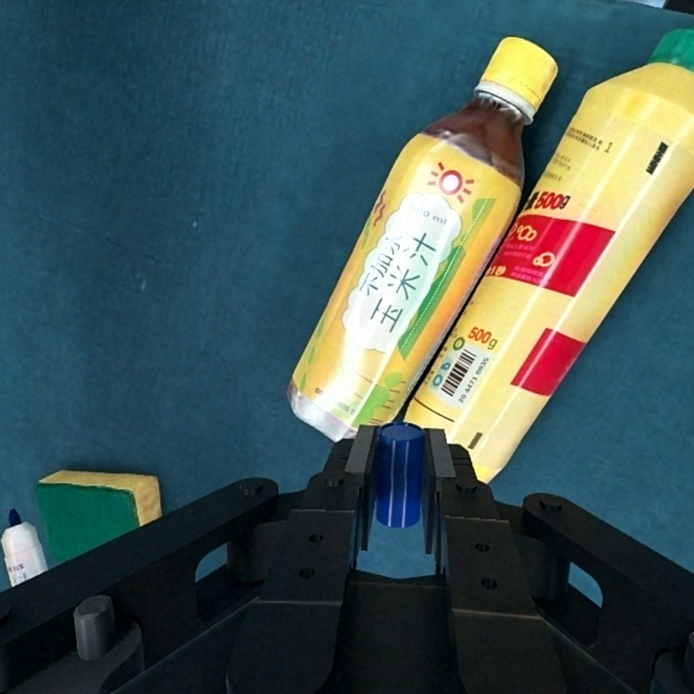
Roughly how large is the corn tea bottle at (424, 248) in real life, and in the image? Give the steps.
Actual size ~ 18.4 cm
Endpoints: (330, 438), (505, 86)
Size in the image = sqrt((505 - 330)**2 + (438 - 86)**2) = 393 px
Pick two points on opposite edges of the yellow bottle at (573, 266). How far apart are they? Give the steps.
Actual size ~ 5.6 cm
Endpoints: (513, 226), (617, 297)
Size in the image = sqrt((617 - 513)**2 + (297 - 226)**2) = 126 px
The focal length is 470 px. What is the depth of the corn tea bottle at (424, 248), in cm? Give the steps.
Distance from the camera = focal length * actual size / size in the image = 470 * 18.4 / 393 = 22.0 cm
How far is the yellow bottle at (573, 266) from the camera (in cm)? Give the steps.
Distance from the camera = focal length * actual size / size in the image = 470 * 5.6 / 126 = 20.9 cm
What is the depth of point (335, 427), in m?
0.243
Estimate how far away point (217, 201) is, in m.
0.302
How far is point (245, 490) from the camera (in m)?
0.104
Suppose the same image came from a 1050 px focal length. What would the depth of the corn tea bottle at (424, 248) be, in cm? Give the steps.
Distance from the camera = focal length * actual size / size in the image = 1050 * 18.4 / 393 = 49.2 cm
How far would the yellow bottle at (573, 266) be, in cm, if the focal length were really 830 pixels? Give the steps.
Distance from the camera = focal length * actual size / size in the image = 830 * 5.6 / 126 = 36.9 cm
